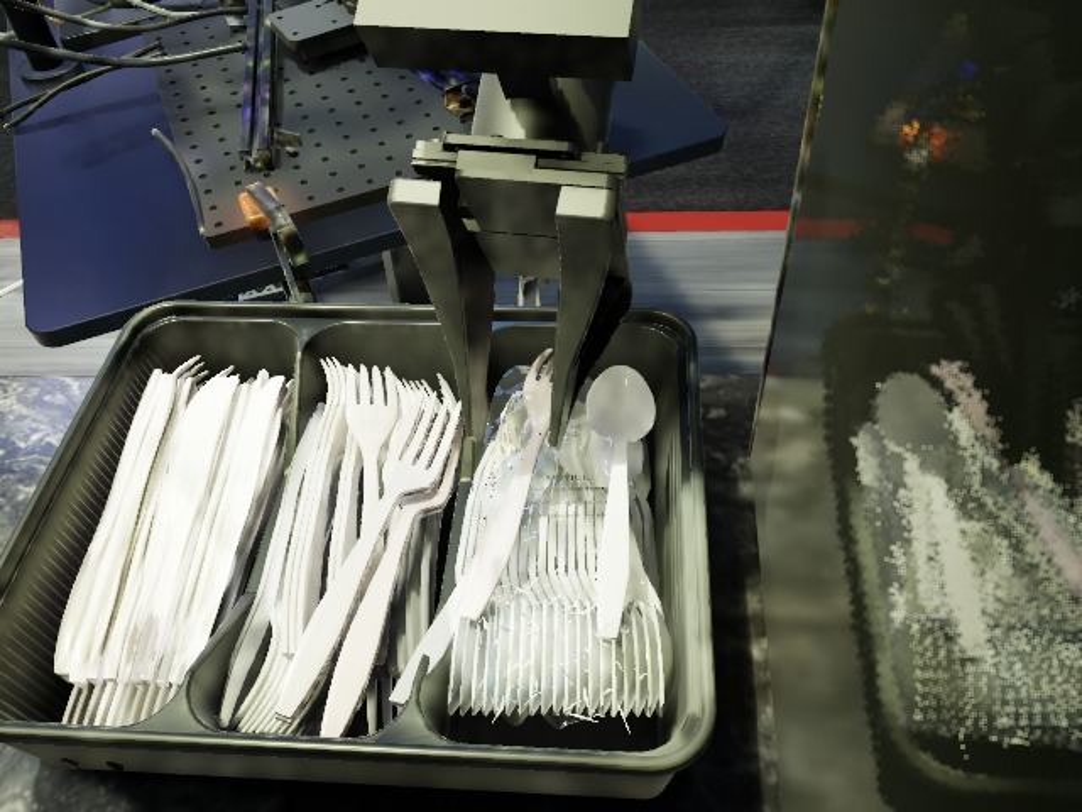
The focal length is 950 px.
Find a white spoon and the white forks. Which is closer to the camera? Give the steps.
White spoon: pixel (624, 423), depth ≈ 46.2 cm
White forks: pixel (318, 635), depth ≈ 39.7 cm
Depths: 39.7 < 46.2
Closer: white forks
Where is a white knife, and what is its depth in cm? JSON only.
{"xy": [230, 682], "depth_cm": 39.9}
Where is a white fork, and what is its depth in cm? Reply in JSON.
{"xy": [489, 550], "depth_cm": 40.9}
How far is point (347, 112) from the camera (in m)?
0.869
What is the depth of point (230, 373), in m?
0.539
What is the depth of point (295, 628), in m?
0.408
